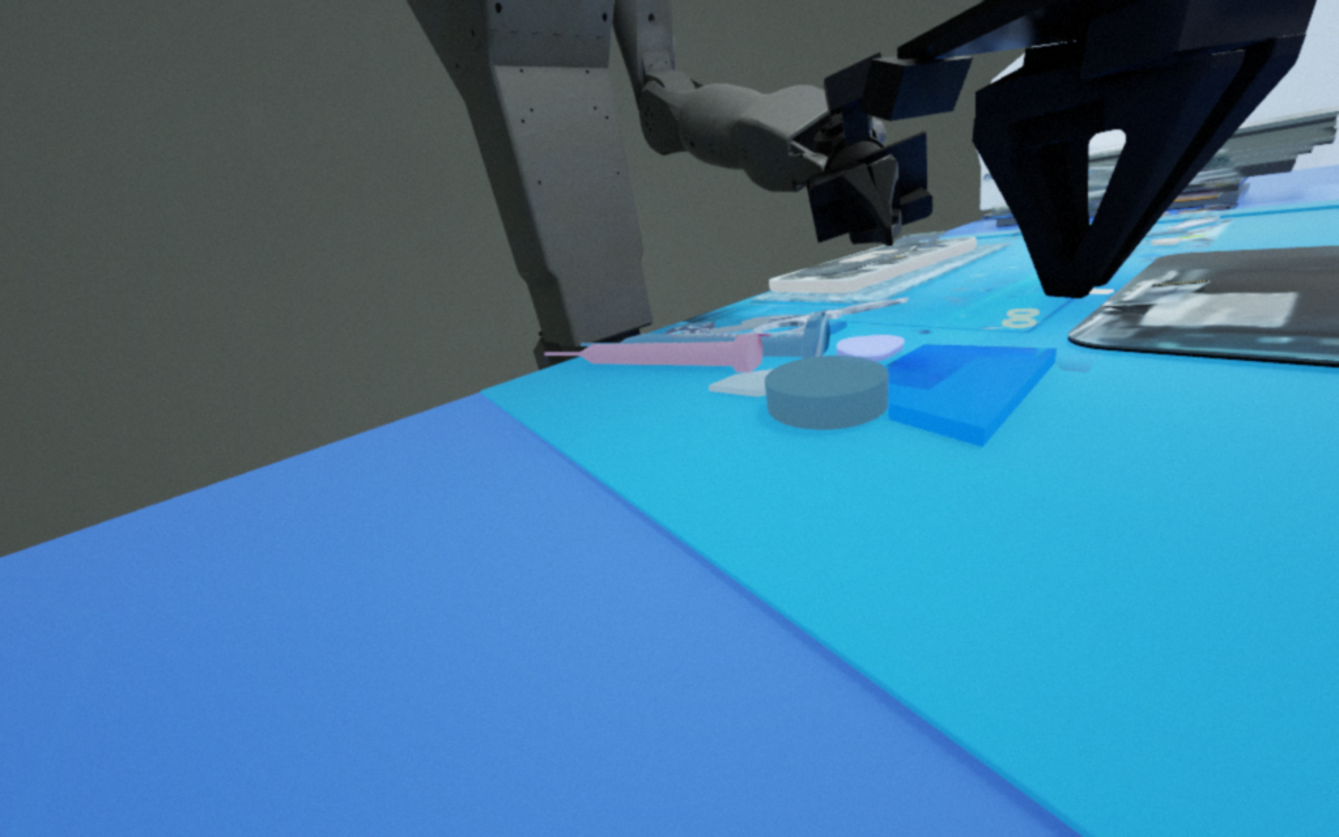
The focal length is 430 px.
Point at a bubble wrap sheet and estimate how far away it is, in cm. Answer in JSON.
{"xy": [906, 284], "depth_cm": 24.4}
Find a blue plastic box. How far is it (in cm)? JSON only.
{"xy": [966, 409], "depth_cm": 10.3}
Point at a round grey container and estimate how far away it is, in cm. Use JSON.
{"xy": [820, 404], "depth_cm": 11.2}
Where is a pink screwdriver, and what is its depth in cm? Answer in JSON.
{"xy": [664, 353], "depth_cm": 18.9}
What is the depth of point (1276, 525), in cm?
6.5
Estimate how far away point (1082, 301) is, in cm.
17.3
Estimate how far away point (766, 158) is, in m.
0.547
